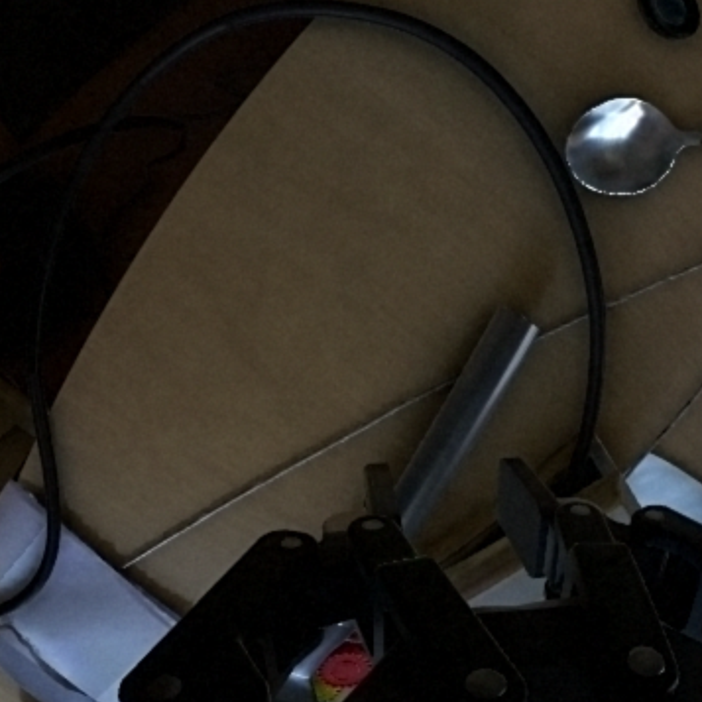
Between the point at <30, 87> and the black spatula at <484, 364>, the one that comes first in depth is the black spatula at <484, 364>.
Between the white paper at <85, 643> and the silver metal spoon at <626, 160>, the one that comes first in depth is the silver metal spoon.
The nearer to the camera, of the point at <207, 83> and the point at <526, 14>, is the point at <526, 14>.
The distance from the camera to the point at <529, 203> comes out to 22.0 centimeters.
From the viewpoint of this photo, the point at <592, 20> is 19.8 centimeters away.
